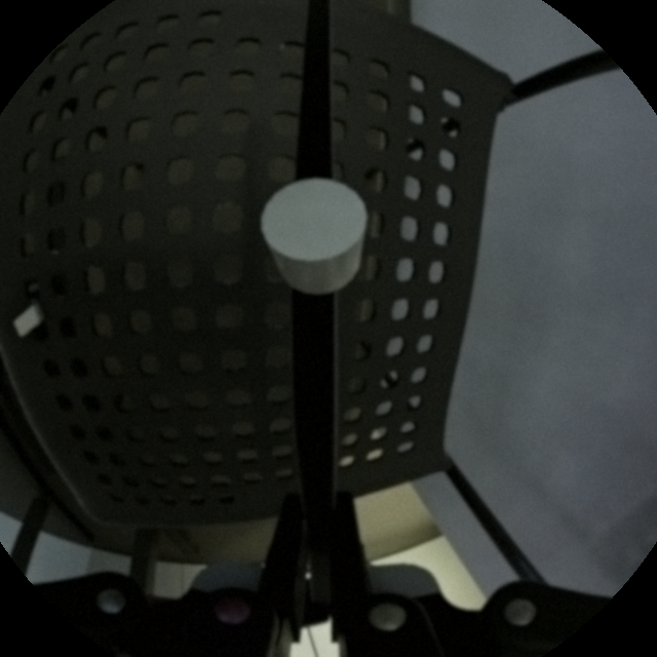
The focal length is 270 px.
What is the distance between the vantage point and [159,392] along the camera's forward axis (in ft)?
0.383

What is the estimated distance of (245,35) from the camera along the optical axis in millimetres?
67

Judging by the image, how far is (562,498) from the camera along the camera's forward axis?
0.160 metres

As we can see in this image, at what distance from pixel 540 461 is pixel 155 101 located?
0.405m

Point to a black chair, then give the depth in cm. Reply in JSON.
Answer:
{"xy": [45, 424], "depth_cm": 9.6}

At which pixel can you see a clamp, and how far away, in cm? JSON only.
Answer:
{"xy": [311, 252], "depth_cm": 2.4}

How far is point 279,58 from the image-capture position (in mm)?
78

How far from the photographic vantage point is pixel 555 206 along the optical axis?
183mm

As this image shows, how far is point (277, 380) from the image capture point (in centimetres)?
13.5

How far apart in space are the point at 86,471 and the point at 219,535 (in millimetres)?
1048

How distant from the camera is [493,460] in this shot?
0.265 m

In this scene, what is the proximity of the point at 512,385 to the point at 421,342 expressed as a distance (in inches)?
7.66

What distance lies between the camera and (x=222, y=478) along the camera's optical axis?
69.4cm

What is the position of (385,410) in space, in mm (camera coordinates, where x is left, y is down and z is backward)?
(-122, 175, -553)

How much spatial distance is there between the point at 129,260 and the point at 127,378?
0.059 meters

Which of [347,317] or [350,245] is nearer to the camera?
[350,245]

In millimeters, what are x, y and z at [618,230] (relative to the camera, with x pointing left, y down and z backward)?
(-246, -83, -121)

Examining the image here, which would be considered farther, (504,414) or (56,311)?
(504,414)

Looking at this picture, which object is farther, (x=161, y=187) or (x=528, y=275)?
(x=528, y=275)
